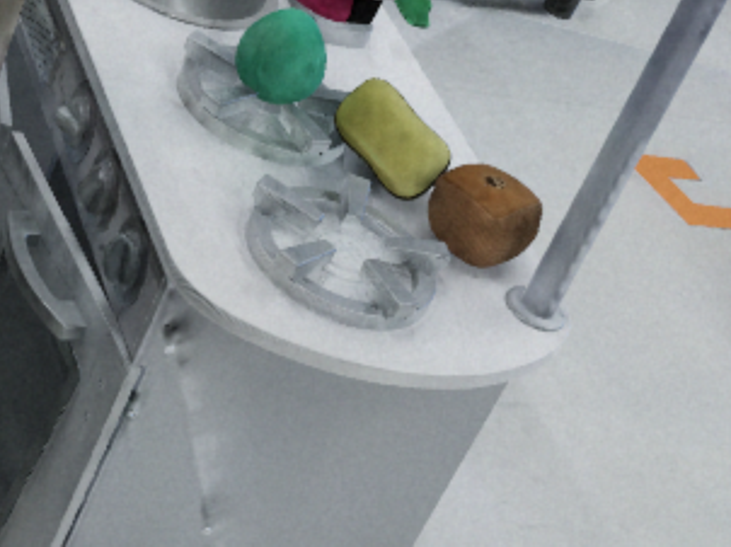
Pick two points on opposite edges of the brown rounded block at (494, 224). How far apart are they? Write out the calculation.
Physical span: about 7.8 cm
Edge pixels: (443, 173), (522, 252)
Span in the image = sqrt((522 - 443)^2 + (252 - 173)^2) = 112 px
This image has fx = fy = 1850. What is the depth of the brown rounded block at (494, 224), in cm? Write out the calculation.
Depth = focal length * physical span / span in the image = 1850 * 7.8 / 112 = 128.8 cm
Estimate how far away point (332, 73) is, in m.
1.430
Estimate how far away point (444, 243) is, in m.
1.236
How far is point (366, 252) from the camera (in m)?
1.218
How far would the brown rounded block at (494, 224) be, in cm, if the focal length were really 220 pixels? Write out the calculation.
Depth = focal length * physical span / span in the image = 220 * 7.8 / 112 = 15.3 cm
